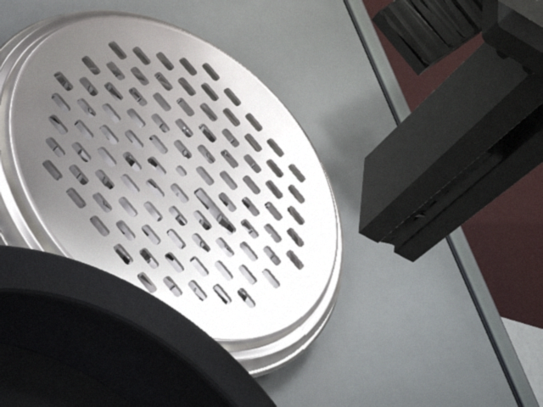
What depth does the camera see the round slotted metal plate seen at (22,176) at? 62.4 centimeters
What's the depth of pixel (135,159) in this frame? 65.6 centimeters
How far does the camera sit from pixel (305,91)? 77.1 centimeters
